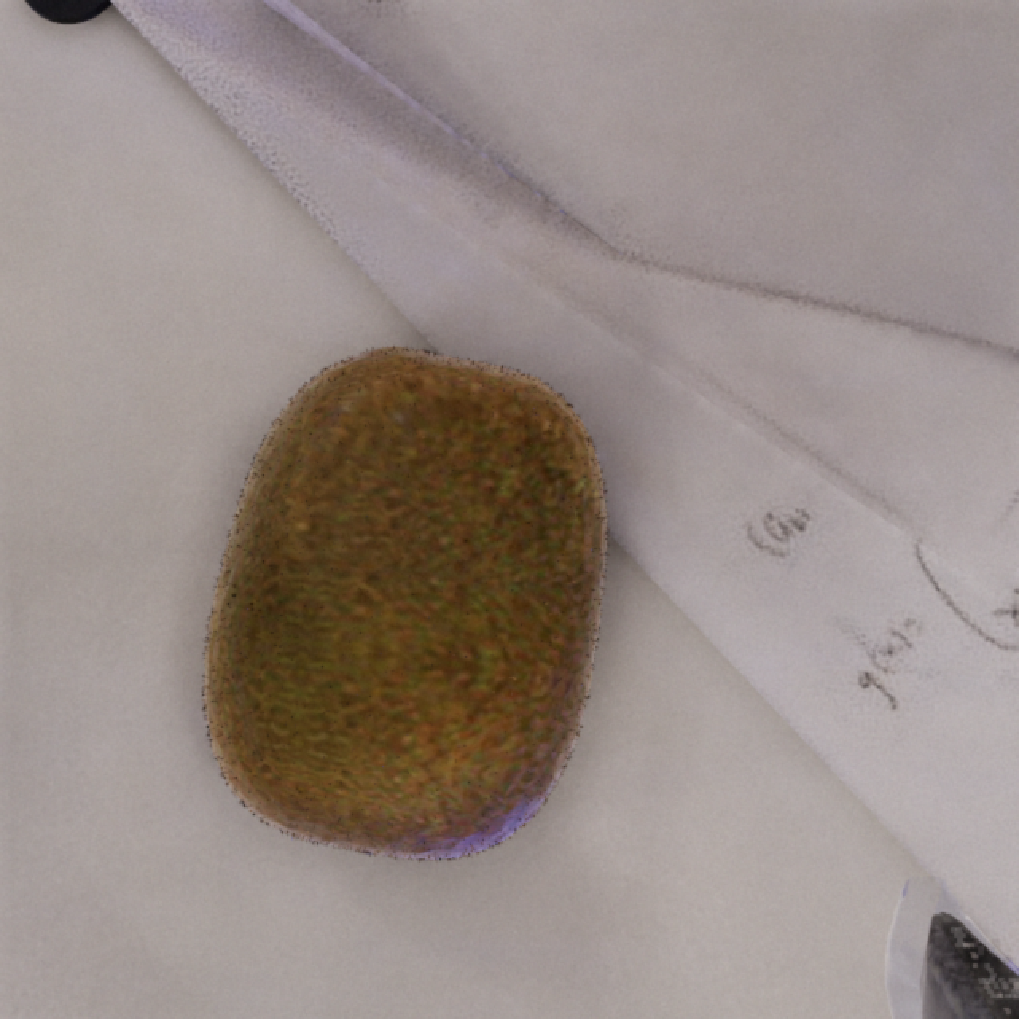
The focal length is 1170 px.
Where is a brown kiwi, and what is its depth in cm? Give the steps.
Position in the image: (480, 628)
Endpoints: (367, 854), (447, 356)
Size in the image = sqrt((447 - 367)^2 + (854 - 356)^2) = 504 px
Actual size: about 6.2 cm
Depth = focal length * actual size / size in the image = 1170 * 6.2 / 504 = 14.4 cm
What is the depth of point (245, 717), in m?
0.141
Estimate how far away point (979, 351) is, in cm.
18.8
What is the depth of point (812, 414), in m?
0.188
